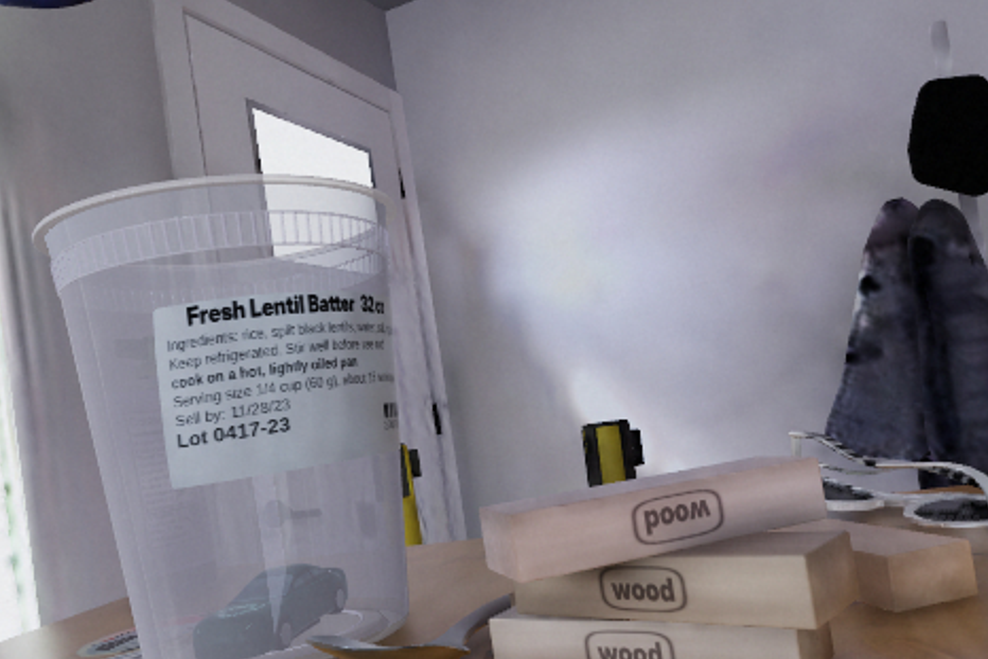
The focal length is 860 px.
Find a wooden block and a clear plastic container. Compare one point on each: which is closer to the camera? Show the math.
Wooden block: at (685, 579), depth ≈ 18.1 cm
Clear plastic container: at (257, 441), depth ≈ 24.2 cm
Depths: 18.1 < 24.2
Closer: wooden block
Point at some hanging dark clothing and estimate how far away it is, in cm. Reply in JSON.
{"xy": [961, 342], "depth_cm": 183.2}
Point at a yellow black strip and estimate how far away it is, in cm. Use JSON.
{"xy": [611, 460], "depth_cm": 120.7}
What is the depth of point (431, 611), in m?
0.301
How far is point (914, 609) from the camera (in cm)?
21.7
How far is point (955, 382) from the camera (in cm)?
183.8
